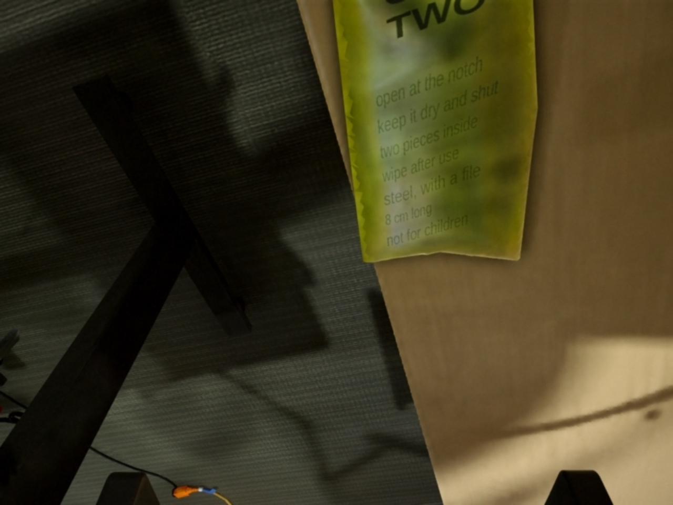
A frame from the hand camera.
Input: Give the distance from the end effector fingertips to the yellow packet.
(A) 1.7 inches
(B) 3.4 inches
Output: B
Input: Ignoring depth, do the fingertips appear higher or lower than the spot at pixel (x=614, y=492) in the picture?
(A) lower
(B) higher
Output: B
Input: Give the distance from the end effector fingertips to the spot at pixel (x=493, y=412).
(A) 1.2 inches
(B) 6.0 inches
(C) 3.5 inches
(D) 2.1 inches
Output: B
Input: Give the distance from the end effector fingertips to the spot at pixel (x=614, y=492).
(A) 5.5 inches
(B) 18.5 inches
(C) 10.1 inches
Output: C
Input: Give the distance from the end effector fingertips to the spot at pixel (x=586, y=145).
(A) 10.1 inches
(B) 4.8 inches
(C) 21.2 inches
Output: B
